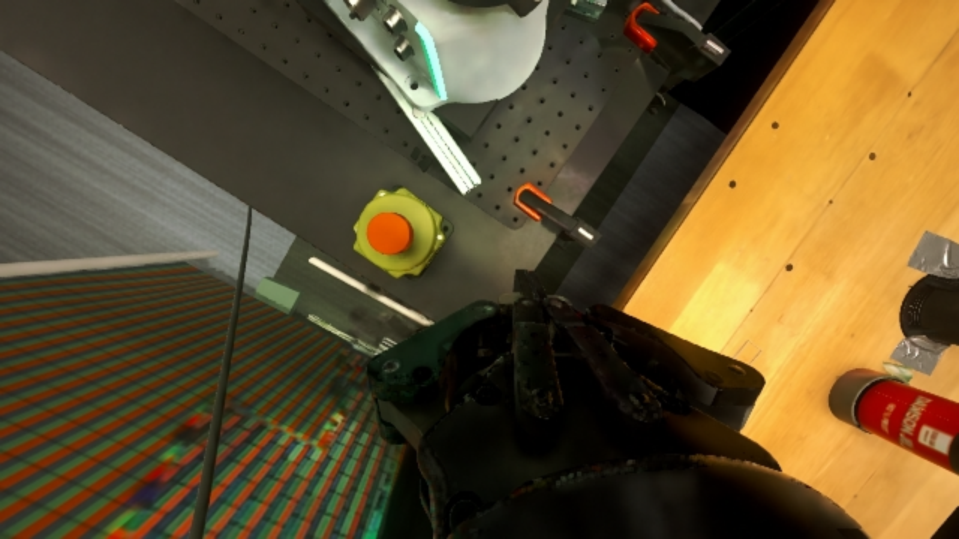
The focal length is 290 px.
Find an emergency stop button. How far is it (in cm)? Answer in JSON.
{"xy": [397, 238], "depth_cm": 25.8}
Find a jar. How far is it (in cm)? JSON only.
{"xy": [932, 418], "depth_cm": 30.6}
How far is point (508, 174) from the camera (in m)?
0.34
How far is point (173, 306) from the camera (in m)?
0.81
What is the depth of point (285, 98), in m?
0.33
